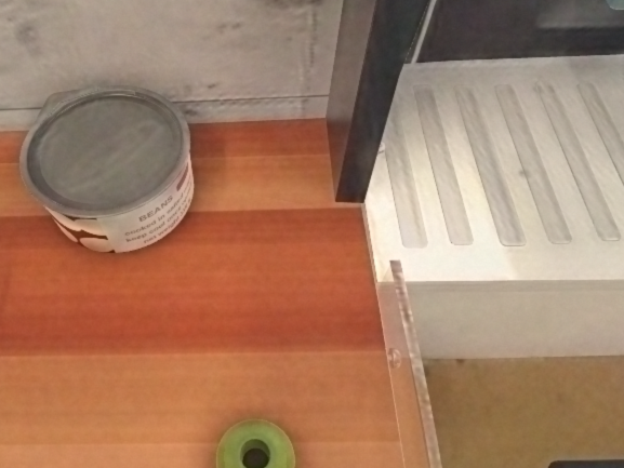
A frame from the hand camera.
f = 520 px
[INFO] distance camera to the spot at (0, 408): 16.6 cm
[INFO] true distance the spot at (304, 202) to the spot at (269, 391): 7.8 cm
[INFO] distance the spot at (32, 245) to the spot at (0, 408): 6.3 cm
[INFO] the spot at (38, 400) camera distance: 16.9 cm
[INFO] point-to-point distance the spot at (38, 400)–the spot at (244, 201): 10.7 cm
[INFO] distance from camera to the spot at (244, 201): 21.6 cm
